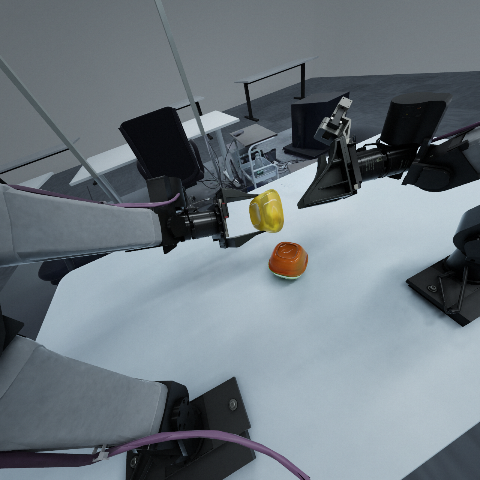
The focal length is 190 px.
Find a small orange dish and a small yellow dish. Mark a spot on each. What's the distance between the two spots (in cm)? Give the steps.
Small orange dish: pixel (284, 257), depth ~ 45.0 cm
Small yellow dish: pixel (267, 203), depth ~ 37.8 cm
Difference in the image plane ~ 12.7 cm
Depth difference = 45.0 - 37.8 = 7.2 cm
Distance = sqrt(difference in the image plane**2 + depth difference**2) = sqrt(12.7**2 + 7.2**2) = 14.6 cm
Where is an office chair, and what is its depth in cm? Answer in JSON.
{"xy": [152, 139], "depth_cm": 142.5}
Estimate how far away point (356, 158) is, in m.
0.326
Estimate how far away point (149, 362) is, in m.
0.434
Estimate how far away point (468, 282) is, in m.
0.366
